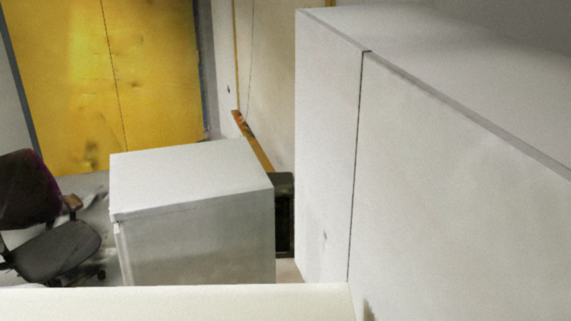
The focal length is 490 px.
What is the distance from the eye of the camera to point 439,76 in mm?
721

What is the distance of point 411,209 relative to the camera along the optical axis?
755mm

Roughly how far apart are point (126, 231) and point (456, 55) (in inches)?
39.68

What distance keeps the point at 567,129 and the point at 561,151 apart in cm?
6.3

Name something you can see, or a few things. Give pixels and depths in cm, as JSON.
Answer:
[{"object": "office chair", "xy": [61, 253], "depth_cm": 296.0}, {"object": "white cabinet", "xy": [315, 229], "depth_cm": 125.3}]

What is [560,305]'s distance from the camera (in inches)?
19.26

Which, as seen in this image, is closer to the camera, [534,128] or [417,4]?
[534,128]

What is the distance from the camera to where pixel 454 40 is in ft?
2.96

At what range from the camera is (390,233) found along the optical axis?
0.84 m

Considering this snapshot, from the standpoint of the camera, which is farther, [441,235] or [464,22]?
[464,22]

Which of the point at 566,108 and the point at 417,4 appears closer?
the point at 566,108

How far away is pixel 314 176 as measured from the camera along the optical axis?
47.09 inches

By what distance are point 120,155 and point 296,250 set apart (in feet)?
2.24

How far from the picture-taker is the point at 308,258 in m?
1.35

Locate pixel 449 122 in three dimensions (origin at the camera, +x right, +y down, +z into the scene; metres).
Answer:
(0.209, -0.048, 0.627)

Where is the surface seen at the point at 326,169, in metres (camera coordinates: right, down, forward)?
(0.093, 0.019, 1.104)

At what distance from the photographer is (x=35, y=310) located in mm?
910

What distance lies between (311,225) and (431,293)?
569 millimetres
